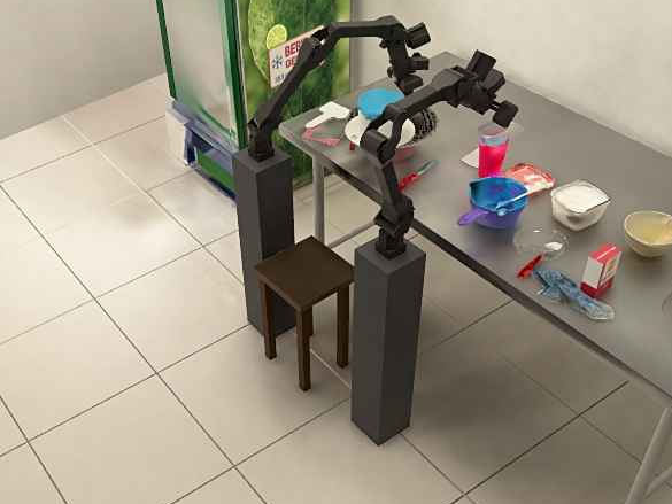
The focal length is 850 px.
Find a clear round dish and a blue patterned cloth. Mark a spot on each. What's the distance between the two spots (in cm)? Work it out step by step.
Clear round dish: at (522, 240), depth ≈ 235.0 cm
Blue patterned cloth: at (561, 288), depth ≈ 217.7 cm
Gap in the image plane ≈ 14.3 cm
Depth gap = 235.0 - 217.7 = 17.3 cm
Straight-line distance = √(gap in the image plane² + depth gap²) = √(14.3² + 17.3²) = 22.4 cm
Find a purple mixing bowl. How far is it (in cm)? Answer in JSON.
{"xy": [503, 188], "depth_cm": 244.4}
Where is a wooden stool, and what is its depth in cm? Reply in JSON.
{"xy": [306, 274], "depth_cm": 281.3}
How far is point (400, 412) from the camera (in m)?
2.781
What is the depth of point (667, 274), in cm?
221.0
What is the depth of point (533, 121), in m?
2.774
